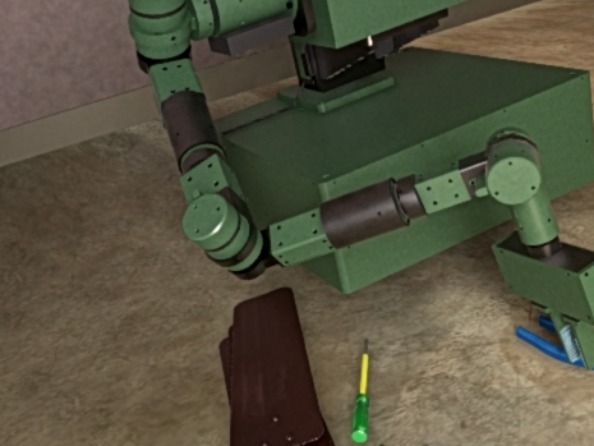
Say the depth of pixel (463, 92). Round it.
Approximately 141 centimetres
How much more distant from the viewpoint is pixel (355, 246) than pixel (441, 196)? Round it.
Approximately 33 centimetres
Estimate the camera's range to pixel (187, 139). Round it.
Approximately 105 centimetres
